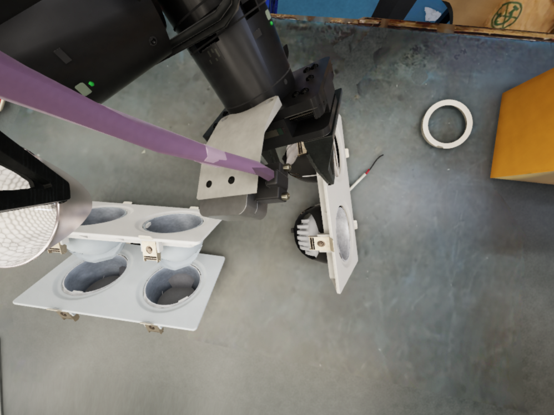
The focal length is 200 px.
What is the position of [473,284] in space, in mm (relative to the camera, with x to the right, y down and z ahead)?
(369, 145, 381)

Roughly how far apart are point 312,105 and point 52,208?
20.6 centimetres

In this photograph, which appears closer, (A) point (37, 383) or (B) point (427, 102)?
(B) point (427, 102)

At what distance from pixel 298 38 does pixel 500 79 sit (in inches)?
14.49

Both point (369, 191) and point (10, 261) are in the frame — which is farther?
point (369, 191)

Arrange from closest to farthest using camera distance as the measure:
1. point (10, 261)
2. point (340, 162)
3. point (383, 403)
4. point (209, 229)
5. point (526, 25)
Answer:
1. point (10, 261)
2. point (209, 229)
3. point (340, 162)
4. point (383, 403)
5. point (526, 25)

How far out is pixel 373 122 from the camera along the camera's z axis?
36.9 cm

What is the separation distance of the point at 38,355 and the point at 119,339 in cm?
18.3

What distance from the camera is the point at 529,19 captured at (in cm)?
46.1

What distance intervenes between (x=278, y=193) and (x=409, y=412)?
56.5 cm

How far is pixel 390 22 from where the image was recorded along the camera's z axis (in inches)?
14.16

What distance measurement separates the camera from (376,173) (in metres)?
0.374

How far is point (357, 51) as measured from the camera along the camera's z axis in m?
0.362

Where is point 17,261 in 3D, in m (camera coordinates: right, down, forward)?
(-0.154, 0.032, 0.117)

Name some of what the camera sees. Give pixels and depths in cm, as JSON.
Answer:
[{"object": "white ring", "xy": [424, 130], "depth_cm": 35.7}]

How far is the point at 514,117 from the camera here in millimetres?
335

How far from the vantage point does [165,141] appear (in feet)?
0.173

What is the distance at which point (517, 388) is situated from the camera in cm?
39.0
